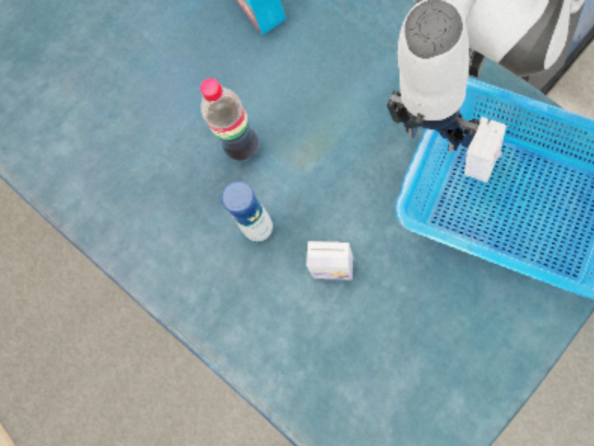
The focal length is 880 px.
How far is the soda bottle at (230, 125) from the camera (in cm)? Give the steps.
Real size ≈ 5.8 cm
Opposite edges: (214, 134), (246, 118)
Size in the image = sqrt((246 - 214)^2 + (134 - 118)^2) = 36 px
Depth = focal length * real size / size in the image = 880 * 5.8 / 36 = 141.8 cm
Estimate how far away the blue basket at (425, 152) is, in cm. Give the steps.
Real size ≈ 26.9 cm
Opposite edges: (500, 265), (557, 107)
Size in the image = sqrt((557 - 500)^2 + (265 - 107)^2) = 168 px
Depth = focal length * real size / size in the image = 880 * 26.9 / 168 = 140.9 cm
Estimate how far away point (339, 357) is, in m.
1.411
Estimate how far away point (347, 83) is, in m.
1.534
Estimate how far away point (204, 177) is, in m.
1.517
